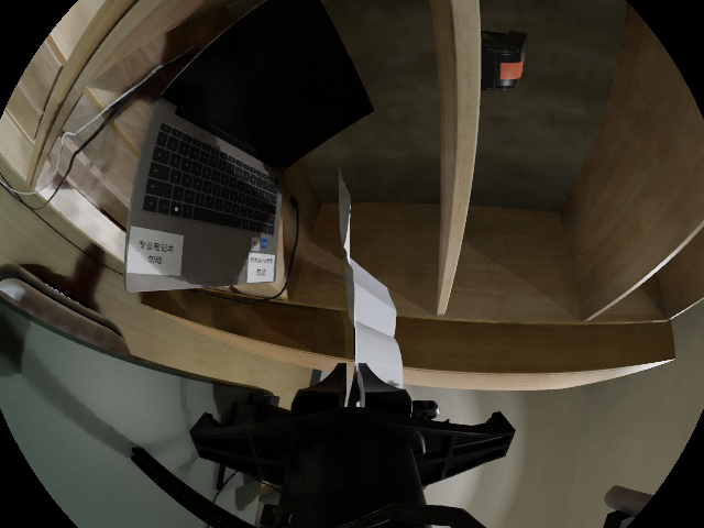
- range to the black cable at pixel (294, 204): 0.565 metres
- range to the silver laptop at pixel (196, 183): 0.298 metres
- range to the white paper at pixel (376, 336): 0.355 metres
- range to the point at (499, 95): 0.408 metres
